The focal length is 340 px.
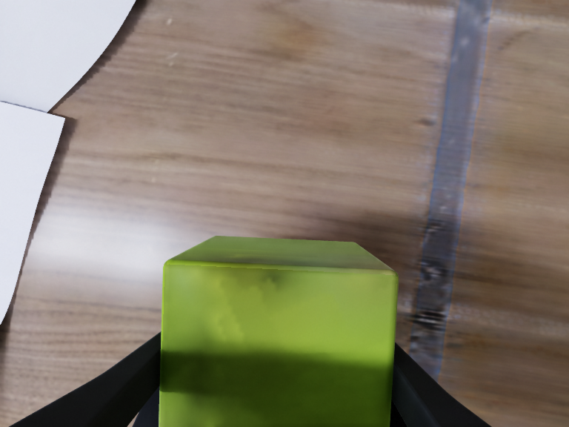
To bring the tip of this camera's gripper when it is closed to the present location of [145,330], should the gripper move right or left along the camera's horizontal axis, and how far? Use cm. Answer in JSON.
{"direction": "left", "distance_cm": 8.3}

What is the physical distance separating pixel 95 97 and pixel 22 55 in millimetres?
50

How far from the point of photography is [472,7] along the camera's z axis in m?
0.202

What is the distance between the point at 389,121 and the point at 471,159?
0.172 feet

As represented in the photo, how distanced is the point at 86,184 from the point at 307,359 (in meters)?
0.189

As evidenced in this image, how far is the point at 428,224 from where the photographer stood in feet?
0.663

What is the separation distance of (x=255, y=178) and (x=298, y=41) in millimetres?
86

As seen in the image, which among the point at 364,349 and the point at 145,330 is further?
the point at 145,330

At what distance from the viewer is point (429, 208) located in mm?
202

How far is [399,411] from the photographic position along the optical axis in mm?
79

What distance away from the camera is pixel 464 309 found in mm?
201

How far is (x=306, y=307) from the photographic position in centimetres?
8.1

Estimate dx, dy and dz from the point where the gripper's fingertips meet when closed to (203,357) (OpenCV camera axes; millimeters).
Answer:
(-18, -5, -24)

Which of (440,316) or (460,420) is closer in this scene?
(460,420)

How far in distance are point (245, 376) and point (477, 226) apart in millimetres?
173

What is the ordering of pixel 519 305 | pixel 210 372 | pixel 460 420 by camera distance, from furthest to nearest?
pixel 519 305
pixel 210 372
pixel 460 420

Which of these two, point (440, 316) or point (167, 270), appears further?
point (440, 316)

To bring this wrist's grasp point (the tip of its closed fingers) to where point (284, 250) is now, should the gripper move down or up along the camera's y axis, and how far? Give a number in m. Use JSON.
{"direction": "up", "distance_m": 0.028}

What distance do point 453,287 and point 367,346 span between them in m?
0.144

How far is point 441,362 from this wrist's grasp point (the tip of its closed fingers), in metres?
0.141

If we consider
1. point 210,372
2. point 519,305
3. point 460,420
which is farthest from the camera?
point 519,305

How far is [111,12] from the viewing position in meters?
0.204

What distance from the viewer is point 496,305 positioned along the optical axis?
200 millimetres

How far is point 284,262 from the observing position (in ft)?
0.283

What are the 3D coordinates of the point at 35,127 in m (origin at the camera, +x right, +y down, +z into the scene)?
(-0.149, -0.052, 0.206)

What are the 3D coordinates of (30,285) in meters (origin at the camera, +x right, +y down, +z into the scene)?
(-0.158, 0.044, 0.213)

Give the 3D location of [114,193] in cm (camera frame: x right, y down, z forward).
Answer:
(-10.4, -1.3, 21.1)
